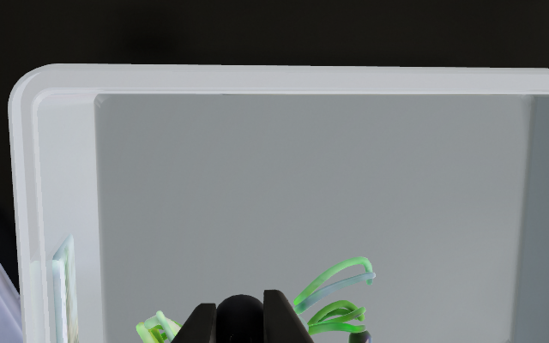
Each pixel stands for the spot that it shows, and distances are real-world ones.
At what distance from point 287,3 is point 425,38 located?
0.162ft

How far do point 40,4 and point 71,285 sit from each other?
3.57 inches

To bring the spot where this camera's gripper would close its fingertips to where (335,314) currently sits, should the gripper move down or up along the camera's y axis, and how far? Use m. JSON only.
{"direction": "down", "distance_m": 0.022}

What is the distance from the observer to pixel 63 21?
0.19 meters

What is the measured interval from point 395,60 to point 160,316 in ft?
0.38

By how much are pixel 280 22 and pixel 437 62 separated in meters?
0.06

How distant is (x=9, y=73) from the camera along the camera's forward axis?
19.3cm

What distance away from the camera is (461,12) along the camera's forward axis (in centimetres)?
21.6

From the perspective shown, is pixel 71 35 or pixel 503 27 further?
pixel 503 27

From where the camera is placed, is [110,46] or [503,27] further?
[503,27]

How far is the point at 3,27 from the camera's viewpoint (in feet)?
0.62

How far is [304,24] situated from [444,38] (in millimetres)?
50

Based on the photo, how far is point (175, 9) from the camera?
0.651 ft

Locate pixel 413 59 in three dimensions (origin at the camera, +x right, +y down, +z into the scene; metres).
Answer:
(0.048, -0.039, 0.216)

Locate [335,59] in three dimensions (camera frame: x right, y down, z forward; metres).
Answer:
(0.021, -0.038, 0.211)

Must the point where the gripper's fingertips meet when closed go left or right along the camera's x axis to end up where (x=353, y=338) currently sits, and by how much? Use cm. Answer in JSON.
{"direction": "right", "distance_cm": 3.3}

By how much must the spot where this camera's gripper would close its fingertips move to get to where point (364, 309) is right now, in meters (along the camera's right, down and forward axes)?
(0.038, 0.021, 0.106)

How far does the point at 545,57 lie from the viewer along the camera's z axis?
0.23m

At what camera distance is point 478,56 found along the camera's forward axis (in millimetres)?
220

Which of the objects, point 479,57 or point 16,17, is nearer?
point 16,17

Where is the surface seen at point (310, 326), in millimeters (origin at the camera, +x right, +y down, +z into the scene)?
(12, 51, 209)

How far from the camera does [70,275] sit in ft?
0.49

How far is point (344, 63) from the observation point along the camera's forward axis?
0.21 meters

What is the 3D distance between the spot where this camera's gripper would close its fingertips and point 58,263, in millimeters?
48
